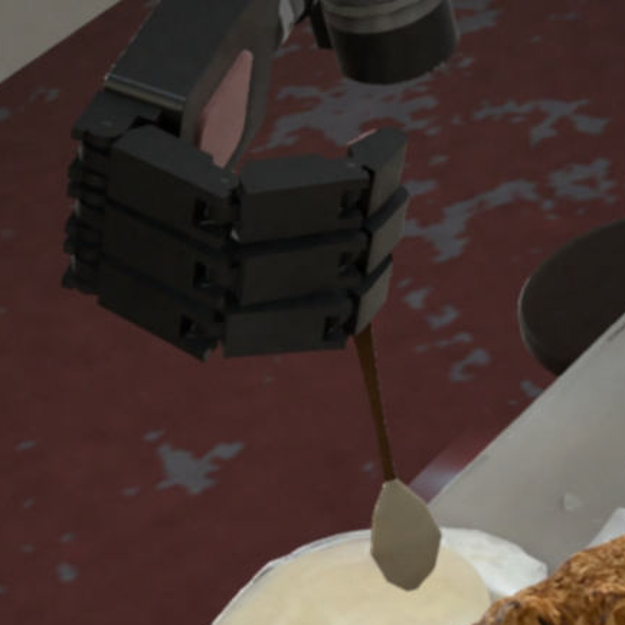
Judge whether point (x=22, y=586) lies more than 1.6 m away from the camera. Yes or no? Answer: yes
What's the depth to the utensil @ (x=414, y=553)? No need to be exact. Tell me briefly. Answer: Depth: 1.2 m.
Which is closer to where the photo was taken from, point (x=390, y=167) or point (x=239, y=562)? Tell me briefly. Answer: Point (x=390, y=167) is closer.
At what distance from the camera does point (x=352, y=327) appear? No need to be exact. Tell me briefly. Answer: About 1.2 m from the camera.
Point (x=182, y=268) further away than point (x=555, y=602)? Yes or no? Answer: no
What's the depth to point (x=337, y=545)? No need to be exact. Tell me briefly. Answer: Maybe 1.6 m.
